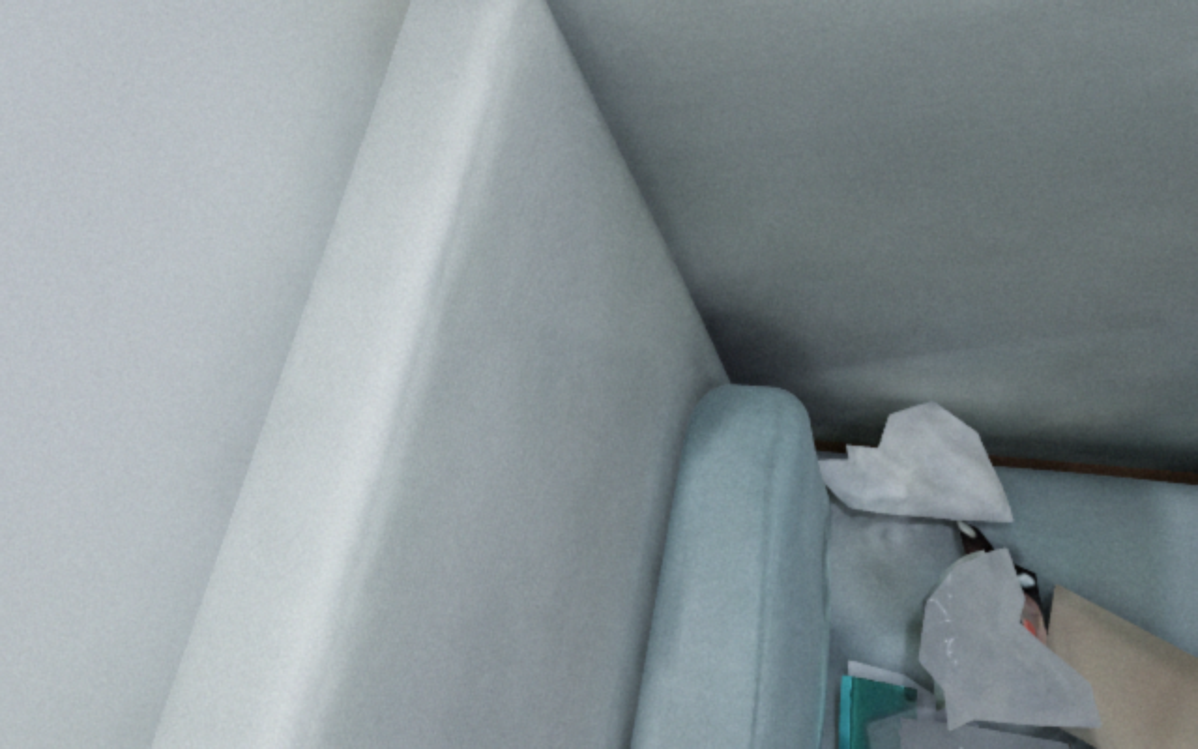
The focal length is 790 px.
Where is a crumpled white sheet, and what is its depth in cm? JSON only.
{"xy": [927, 437], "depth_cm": 79.0}
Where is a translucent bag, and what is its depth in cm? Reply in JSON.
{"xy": [964, 620], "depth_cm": 62.9}
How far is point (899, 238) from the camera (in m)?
0.538
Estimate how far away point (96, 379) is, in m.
0.276
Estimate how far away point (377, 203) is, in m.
0.336
